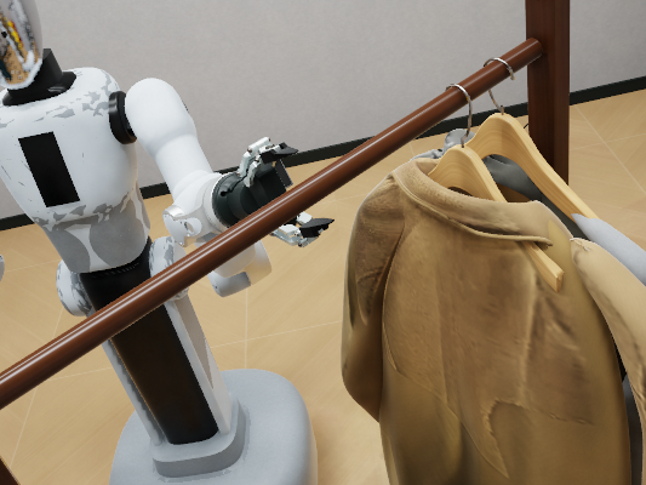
Could you estimate how far the light wooden hanger seen at (497, 140) is from the camera?
[A] 2.84 metres [B] 0.91 metres [C] 0.51 metres [D] 1.60 metres

[B]

Estimate the camera's range to the surface at (315, 478).
[A] 2.06 metres [B] 3.42 metres

[A]

Give me the depth of the surface at (361, 422).
[A] 1.59 metres [B] 0.76 metres [C] 2.30 metres [D] 1.10 metres

[C]

How far from the camera would you say the surface at (230, 444) is?
[A] 0.95 metres [B] 1.91 metres

[B]

